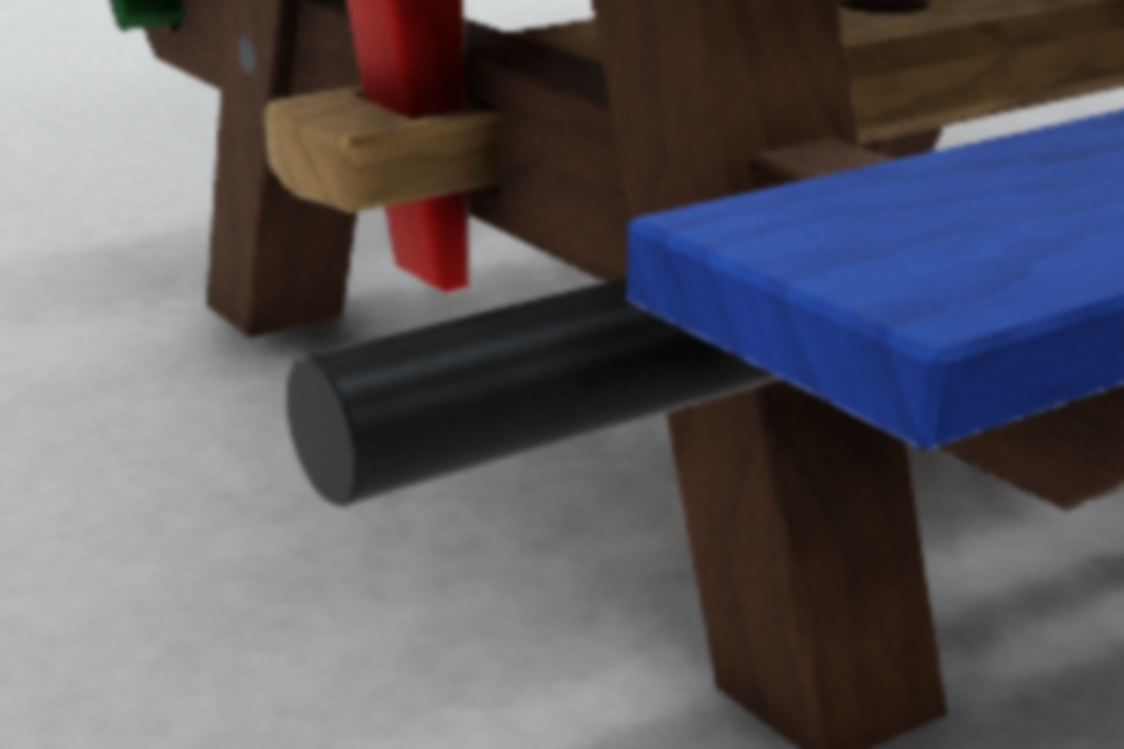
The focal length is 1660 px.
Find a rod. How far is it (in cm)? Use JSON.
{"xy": [348, 407], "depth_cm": 11.1}
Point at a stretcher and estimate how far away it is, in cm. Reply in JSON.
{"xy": [992, 40], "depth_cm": 20.0}
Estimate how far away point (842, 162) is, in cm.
13.9
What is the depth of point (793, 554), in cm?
14.7
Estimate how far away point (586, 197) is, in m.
0.16
